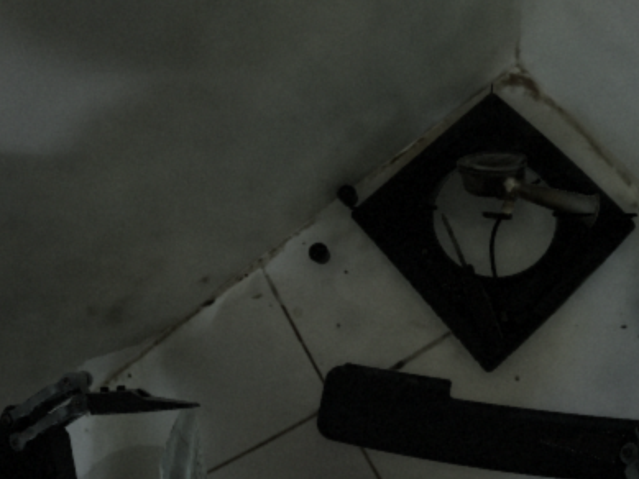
(1) How far from the camera would you say point (478, 309) is?
Solution: roughly 437 mm
(2) Please tell me the depth of point (482, 450) as seen from the camera.
Solution: roughly 405 mm
(3) i need the depth for point (337, 392)
Solution: roughly 463 mm
